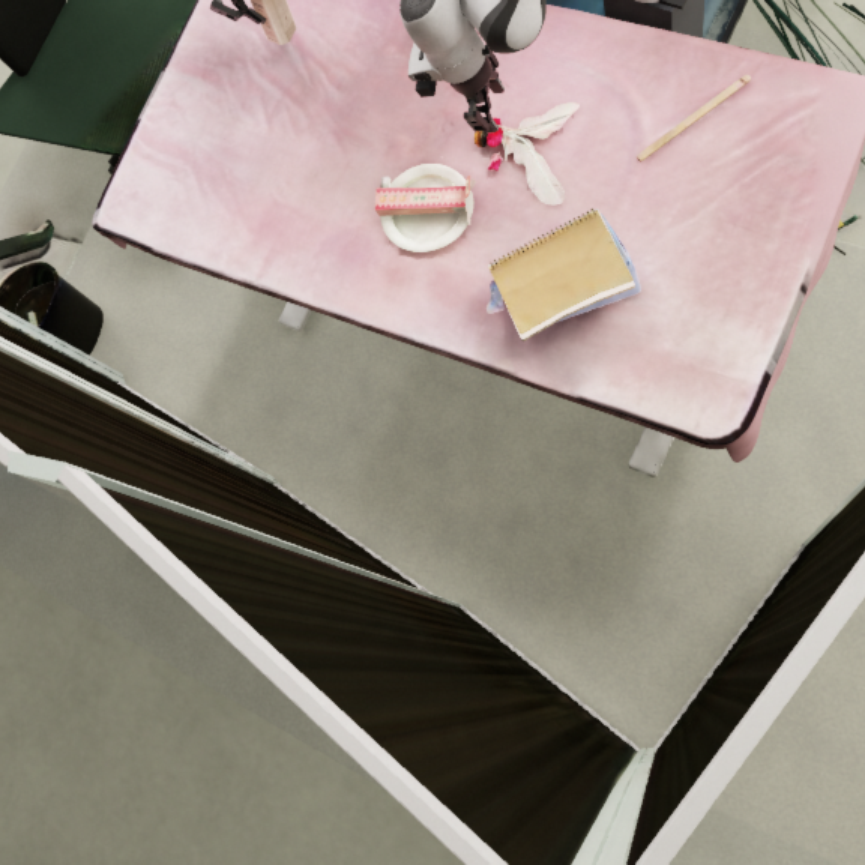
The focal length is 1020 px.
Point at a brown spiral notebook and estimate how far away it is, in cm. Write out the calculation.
Pixel: (572, 253)
Endpoints: (504, 300), (617, 246)
Size in the image = √((617 − 504)² + (300 − 246)²) = 125 px
Physical size ≈ 20.5 cm
Depth = focal length × physical size ÷ size in the image = 1020 × 20.5 ÷ 125 = 167.3 cm
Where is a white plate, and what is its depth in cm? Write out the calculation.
Pixel: (445, 224)
Endpoints: (386, 234), (463, 231)
Size in the image = √((463 − 386)² + (234 − 231)²) = 77 px
Physical size ≈ 14.9 cm
Depth = focal length × physical size ÷ size in the image = 1020 × 14.9 ÷ 77 = 197.4 cm
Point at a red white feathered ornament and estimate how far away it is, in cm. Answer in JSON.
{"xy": [527, 156], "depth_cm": 189.1}
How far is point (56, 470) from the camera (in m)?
0.862
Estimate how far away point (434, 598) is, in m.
2.188
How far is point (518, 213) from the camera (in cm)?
188.7
